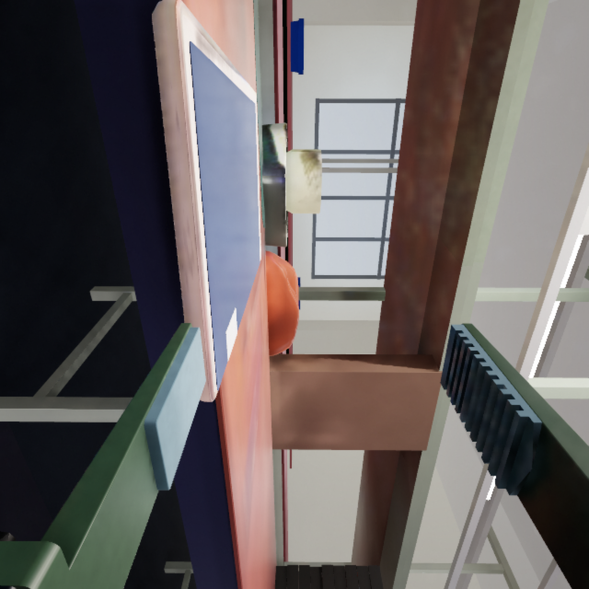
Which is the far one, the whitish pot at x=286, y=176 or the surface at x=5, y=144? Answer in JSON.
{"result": "surface at x=5, y=144"}
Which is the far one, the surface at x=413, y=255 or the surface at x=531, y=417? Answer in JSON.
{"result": "surface at x=413, y=255"}
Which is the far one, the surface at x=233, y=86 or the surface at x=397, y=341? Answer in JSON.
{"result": "surface at x=397, y=341"}
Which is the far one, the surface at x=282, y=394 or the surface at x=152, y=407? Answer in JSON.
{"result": "surface at x=282, y=394"}
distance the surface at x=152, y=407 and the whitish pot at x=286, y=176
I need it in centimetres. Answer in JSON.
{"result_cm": 63.2}
